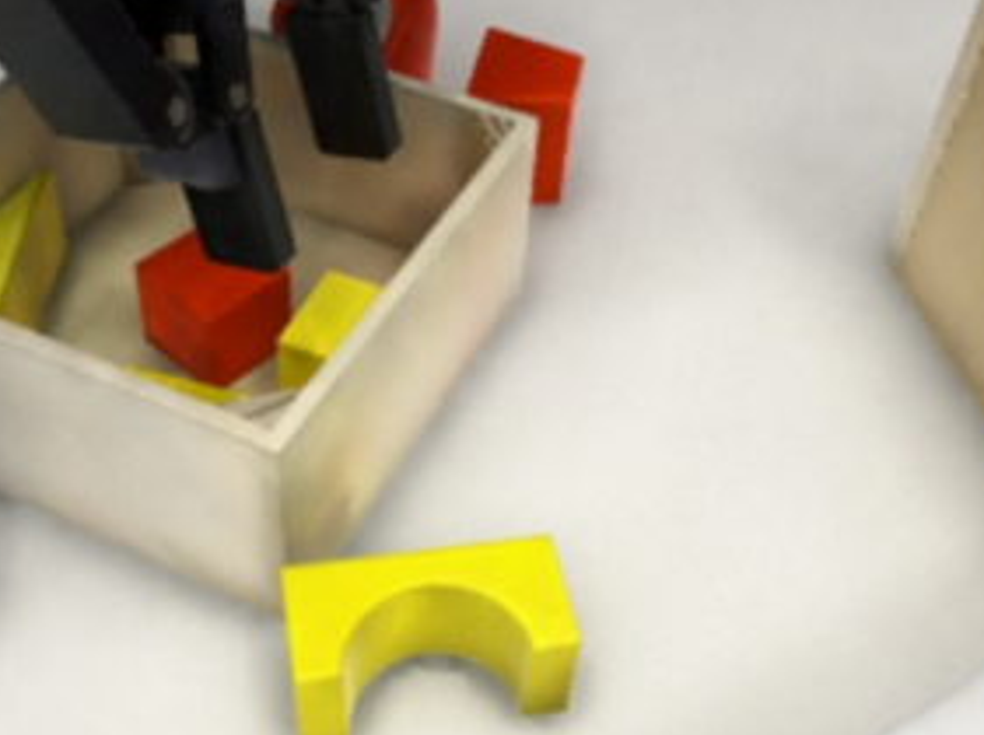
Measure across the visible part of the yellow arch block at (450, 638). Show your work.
Physical span ≈ 6.0 cm
Edges: (290, 658), (577, 623)
Span in the image = √((577 - 290)² + (658 - 623)²) = 289 px
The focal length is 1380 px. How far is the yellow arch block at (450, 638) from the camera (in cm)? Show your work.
Distance = focal length · physical span / span in the image = 1380 · 6.0 / 289 = 28.7 cm
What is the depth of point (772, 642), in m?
0.33
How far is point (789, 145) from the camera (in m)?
0.46
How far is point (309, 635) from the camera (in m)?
0.28
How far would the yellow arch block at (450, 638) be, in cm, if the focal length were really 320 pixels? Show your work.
Distance = focal length · physical span / span in the image = 320 · 6.0 / 289 = 6.6 cm
